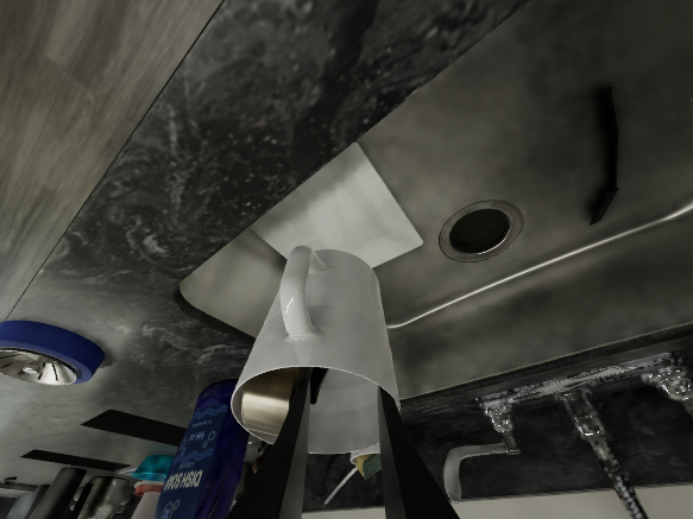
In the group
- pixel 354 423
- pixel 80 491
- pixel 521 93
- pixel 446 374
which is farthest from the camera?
pixel 80 491

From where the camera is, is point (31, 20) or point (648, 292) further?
point (31, 20)

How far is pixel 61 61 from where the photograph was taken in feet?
2.754

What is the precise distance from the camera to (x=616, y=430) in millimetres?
383

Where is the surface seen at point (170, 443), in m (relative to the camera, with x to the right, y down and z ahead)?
(-0.399, 0.414, 0.655)

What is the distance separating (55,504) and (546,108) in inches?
54.48

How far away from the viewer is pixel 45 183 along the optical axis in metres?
1.157

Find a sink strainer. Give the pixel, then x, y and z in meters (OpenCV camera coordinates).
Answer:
(31,360), at (-0.363, 0.114, 0.326)

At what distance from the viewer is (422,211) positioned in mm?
370

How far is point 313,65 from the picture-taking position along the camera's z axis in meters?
0.130

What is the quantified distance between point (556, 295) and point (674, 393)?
0.474 ft

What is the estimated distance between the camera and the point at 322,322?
4.64 inches

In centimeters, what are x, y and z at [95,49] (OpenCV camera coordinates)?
(-78.5, -66.5, 81.6)

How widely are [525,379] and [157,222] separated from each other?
1.535 feet

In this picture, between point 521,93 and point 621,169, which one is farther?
point 621,169

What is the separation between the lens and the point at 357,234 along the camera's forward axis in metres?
0.391

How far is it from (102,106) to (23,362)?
102.7 centimetres

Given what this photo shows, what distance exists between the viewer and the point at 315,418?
15.5 centimetres
